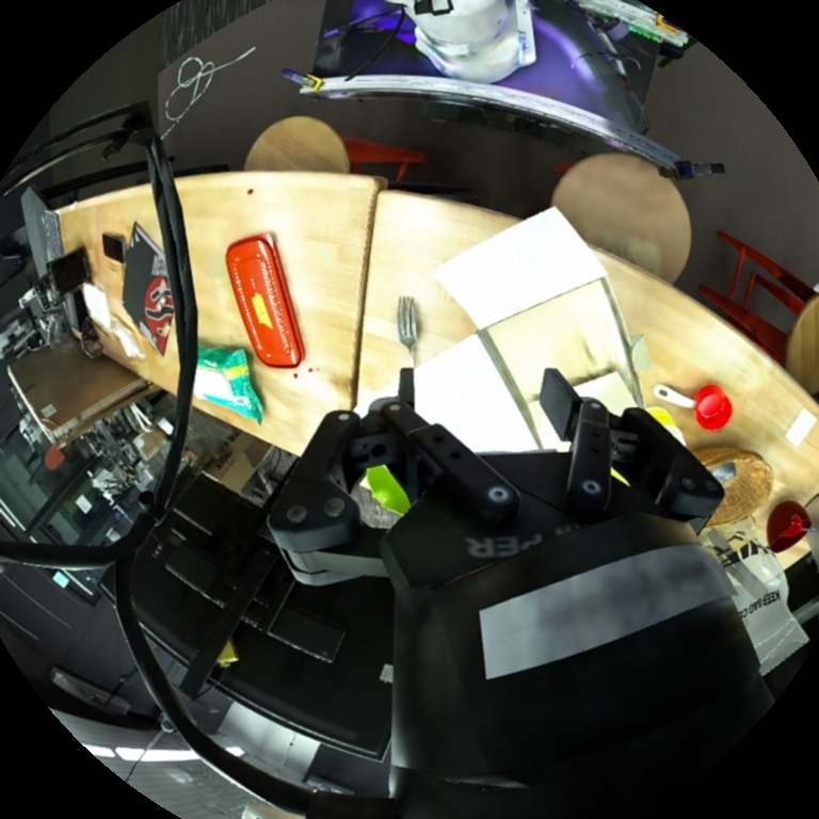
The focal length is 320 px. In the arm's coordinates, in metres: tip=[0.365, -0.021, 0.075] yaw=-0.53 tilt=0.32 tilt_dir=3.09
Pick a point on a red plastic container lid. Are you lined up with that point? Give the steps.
Red plastic container lid: at (260, 288)
Spot straight below the gripper: (493, 319)
Error right in the image ≈ -0.362 m
Error up in the image ≈ -0.030 m (measured parallel to the ground, though from here the point appears above the landing spot)
Image right, in the arm's axes = (cos(yaw), sin(yaw)) = (cos(-0.53), sin(-0.53)) = (0.863, -0.506)
Image up, in the arm's axes = (-sin(yaw), cos(yaw)) = (0.506, 0.863)
Move = error right × image right + error up × image up = -0.362 × (0.863, -0.506) + (-0.030) × (0.506, 0.863) = (-0.328, 0.157) m
Target = tip + move = (0.365, -0.021) + (-0.328, 0.157) = (0.037, 0.136) m
Length of the move = √((-0.328)² + 0.157²) = 0.364 m
Lined up (within 0.02 m)? 0.364 ≥ 0.02, so no
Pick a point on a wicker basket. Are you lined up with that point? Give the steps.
Wicker basket: at (718, 459)
Spot straight below the gripper: (493, 319)
Error right in the image ≈ 0.372 m
Error up in the image ≈ -0.170 m
Image right, in the arm's axes = (cos(yaw), sin(yaw)) = (cos(-0.53), sin(-0.53)) = (0.863, -0.506)
Image up, in the arm's axes = (-sin(yaw), cos(yaw)) = (0.506, 0.863)
Move = error right × image right + error up × image up = 0.372 × (0.863, -0.506) + (-0.170) × (0.506, 0.863) = (0.235, -0.335) m
Target = tip + move = (0.365, -0.021) + (0.235, -0.335) = (0.600, -0.356) m
Length of the move = √(0.235² + (-0.335)²) = 0.409 m
Lined up (within 0.02 m)? 0.409 ≥ 0.02, so no
